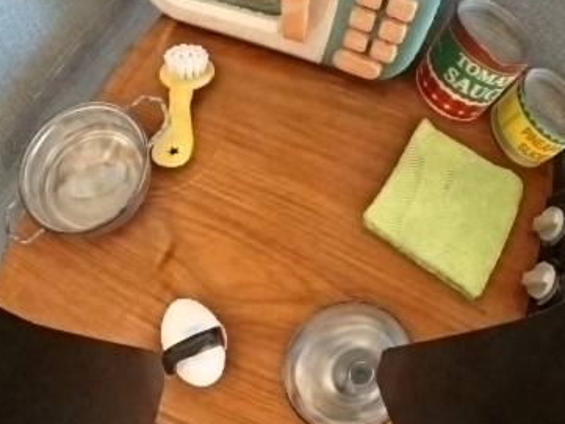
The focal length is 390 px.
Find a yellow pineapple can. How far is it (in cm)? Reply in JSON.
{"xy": [540, 93], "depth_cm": 24.2}
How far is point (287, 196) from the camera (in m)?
0.267
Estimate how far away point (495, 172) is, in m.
0.265
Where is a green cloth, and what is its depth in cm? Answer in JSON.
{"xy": [442, 179], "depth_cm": 26.3}
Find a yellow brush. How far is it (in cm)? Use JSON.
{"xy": [187, 68], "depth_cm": 26.1}
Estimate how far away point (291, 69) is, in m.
0.293
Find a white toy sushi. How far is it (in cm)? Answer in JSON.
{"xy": [190, 349], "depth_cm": 20.6}
